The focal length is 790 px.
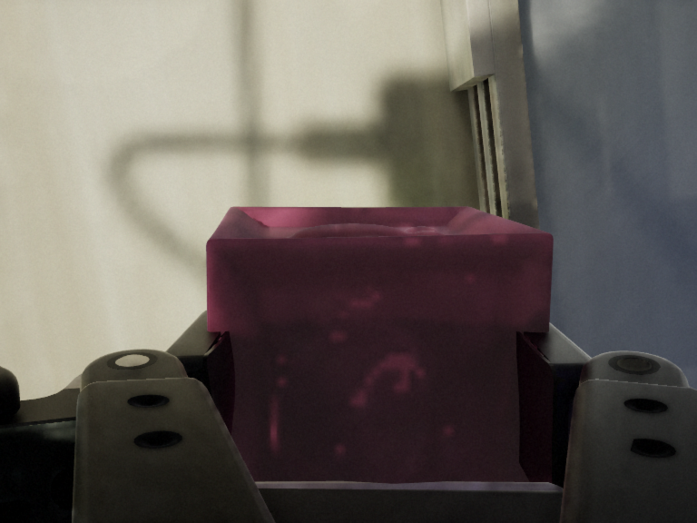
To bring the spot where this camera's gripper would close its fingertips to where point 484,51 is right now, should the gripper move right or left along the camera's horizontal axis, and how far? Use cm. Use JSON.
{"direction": "right", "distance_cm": 3.1}

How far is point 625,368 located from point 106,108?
0.207 m

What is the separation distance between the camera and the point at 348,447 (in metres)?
0.126

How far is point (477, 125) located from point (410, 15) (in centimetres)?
4.2

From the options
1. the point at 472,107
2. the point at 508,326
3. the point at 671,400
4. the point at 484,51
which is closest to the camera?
the point at 671,400

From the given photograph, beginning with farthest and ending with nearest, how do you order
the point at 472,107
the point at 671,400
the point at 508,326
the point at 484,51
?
the point at 472,107 > the point at 484,51 > the point at 508,326 > the point at 671,400

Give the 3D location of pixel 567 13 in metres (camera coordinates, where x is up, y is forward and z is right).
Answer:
(0.081, 0.257, 0.071)

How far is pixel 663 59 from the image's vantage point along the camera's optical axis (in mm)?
259

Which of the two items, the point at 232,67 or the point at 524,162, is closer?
the point at 524,162

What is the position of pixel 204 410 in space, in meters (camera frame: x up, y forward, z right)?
(-0.012, 0.065, -0.012)

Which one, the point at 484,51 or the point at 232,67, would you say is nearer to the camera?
the point at 484,51

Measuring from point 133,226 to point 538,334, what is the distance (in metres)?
0.174

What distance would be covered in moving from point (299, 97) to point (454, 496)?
0.206 meters

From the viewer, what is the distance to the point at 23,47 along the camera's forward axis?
10.02 inches

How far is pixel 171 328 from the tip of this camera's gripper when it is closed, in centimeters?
13.9

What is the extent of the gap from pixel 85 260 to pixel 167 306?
3.1 cm

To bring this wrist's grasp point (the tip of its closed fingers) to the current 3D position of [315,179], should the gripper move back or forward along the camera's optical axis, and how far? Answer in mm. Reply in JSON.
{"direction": "forward", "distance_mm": 116}

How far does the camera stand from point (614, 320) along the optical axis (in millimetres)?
271

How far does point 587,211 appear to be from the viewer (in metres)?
0.266

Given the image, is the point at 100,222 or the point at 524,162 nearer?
the point at 524,162

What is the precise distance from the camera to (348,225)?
14.4 centimetres

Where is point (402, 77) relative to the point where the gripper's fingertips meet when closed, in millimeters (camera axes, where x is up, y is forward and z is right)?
(78, 111, 13)

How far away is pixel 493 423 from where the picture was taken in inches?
5.05

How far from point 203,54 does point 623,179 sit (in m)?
0.144

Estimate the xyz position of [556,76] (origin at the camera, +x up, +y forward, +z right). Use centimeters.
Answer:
(6.1, 26.0, 6.9)

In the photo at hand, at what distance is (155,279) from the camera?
0.265m

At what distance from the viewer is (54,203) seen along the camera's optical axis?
0.858 feet
